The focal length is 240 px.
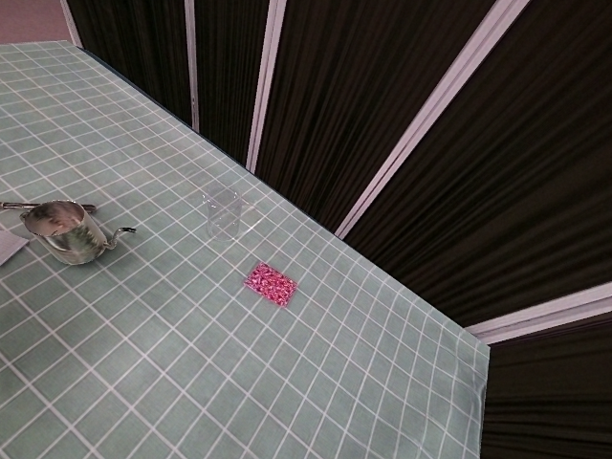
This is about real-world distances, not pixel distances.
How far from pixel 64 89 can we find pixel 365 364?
941 millimetres

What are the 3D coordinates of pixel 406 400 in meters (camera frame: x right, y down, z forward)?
(0.179, 0.303, 0.423)

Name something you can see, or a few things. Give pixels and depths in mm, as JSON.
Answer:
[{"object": "pink patterned rectangle", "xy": [279, 282], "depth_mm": 474}, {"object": "silver metal container", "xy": [57, 231], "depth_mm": 390}, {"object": "clear cylindrical container", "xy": [219, 226], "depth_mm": 443}]

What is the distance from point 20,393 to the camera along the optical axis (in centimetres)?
29.5

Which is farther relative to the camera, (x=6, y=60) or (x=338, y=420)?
(x=6, y=60)

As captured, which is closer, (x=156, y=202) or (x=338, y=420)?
(x=338, y=420)

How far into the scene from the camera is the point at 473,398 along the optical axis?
18.08 inches

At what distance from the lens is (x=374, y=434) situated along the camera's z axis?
379 millimetres

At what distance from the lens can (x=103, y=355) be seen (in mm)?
337

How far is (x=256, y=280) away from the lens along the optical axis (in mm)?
462

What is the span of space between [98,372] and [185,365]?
10.8 cm

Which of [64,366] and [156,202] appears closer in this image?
[64,366]

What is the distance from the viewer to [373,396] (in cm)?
41.1

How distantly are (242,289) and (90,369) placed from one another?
0.746 feet

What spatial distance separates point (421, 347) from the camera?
488mm

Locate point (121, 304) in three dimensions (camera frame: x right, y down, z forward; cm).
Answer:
(-29.1, 11.9, 37.7)

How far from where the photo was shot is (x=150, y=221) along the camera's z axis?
46.8 cm

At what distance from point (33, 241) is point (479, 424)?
0.835 metres
